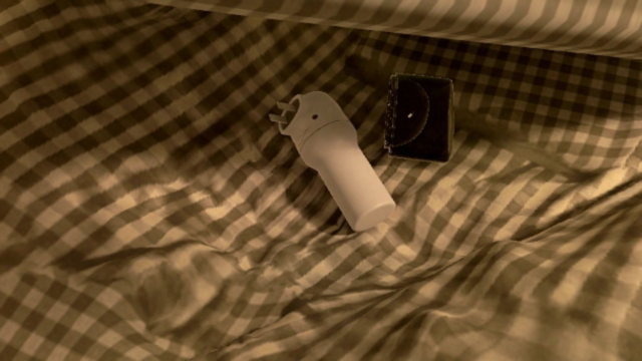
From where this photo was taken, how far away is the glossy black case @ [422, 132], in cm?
42.2 cm
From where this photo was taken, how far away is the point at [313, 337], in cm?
31.4 cm
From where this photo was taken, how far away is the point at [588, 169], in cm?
42.6 cm
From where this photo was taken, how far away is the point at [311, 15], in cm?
25.4 cm
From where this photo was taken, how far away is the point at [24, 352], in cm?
29.5 cm
